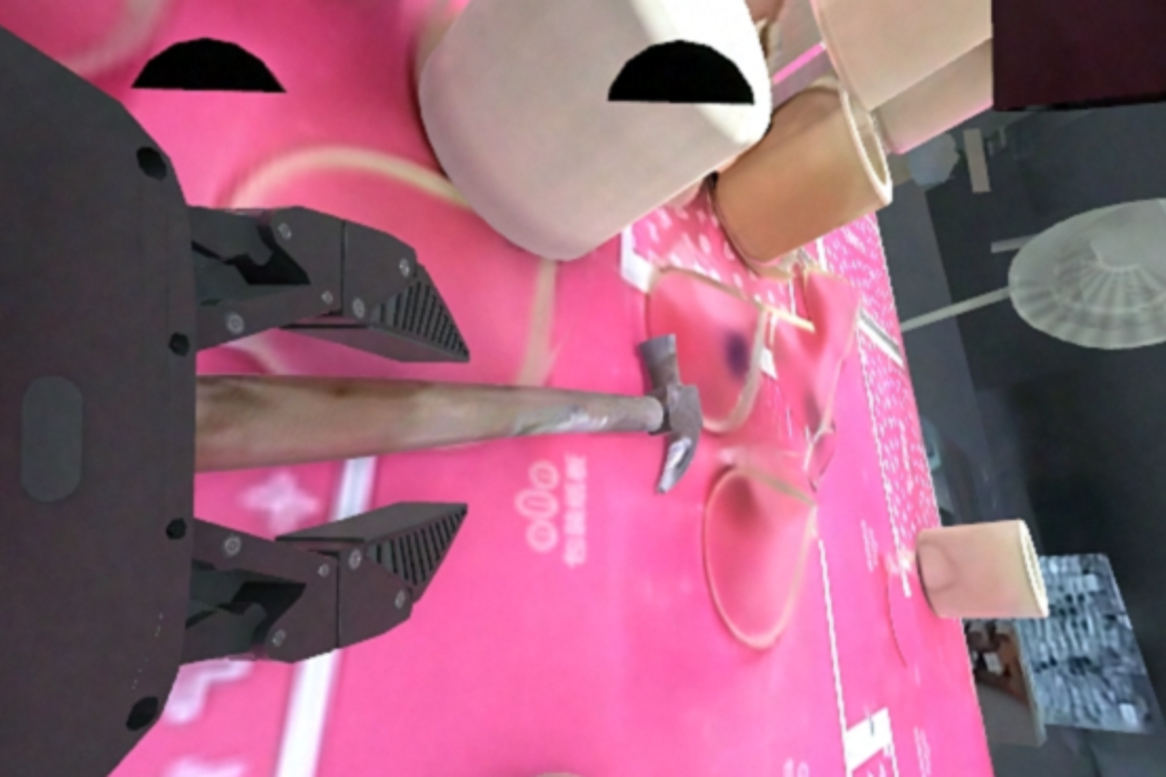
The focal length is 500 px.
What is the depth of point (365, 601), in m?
0.133
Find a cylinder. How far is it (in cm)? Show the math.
Location: (979, 586)
Edges: (918, 568), (1039, 568)
Size in pixels = 1039 − 918 = 121 px
Physical size ≈ 17.3 cm
Distance = focal length × physical size / size in pixels = 500 × 17.3 / 121 = 71.5 cm
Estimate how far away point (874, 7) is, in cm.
36.2
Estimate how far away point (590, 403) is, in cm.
27.2
